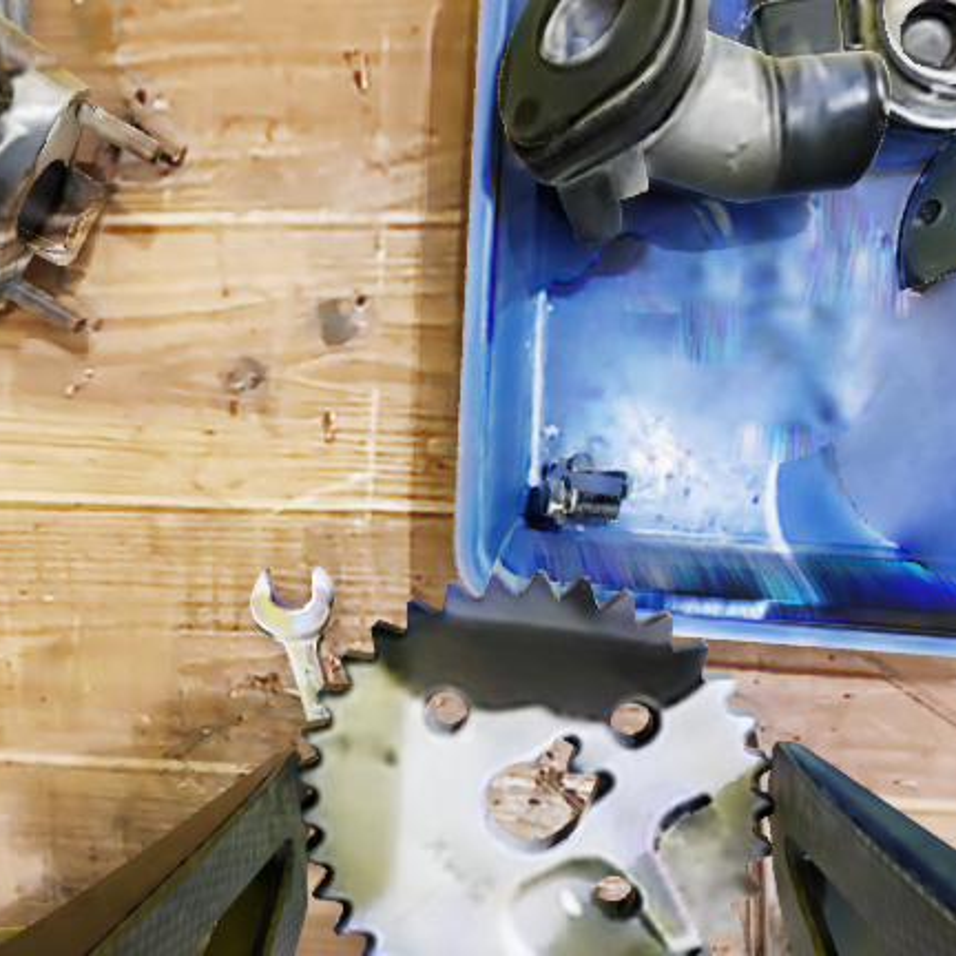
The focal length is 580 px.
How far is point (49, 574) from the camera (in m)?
0.210
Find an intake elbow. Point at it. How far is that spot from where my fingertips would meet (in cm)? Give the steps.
Where the fingertips would meet: at (528, 784), depth ≈ 8.9 cm
Intake elbow: at (689, 85), depth ≈ 12.8 cm
Ahead = object depth - fingertip depth = 12.8 - 8.9 = 3.9 cm
Right of the fingertips ≈ 3.8 cm
Down from the fingertips ≈ -13.4 cm
Total distance = √(ahead² + right² + down²) = √(3.9² + 3.8² + (-13.4)²) = 14.5 cm
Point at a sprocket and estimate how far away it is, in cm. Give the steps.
Location: (381, 729)
Opposite edges: (299, 762), (772, 762)
Span in pixels = 772 - 299 = 473 px
True span ≈ 7.1 cm
Depth = focal length × true span / span in pixels = 580 × 7.1 / 473 = 8.7 cm
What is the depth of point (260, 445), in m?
0.202
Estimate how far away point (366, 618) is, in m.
0.205
